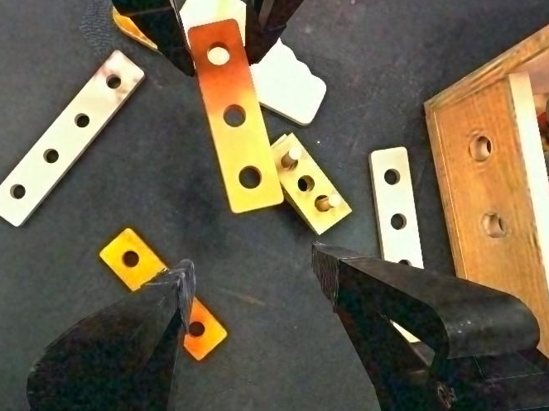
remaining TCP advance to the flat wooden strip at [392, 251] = 9 cm
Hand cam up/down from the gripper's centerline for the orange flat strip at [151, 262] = down
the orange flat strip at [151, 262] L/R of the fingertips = left
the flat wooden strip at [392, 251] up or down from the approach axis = down
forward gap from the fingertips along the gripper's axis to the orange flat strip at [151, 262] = 9 cm
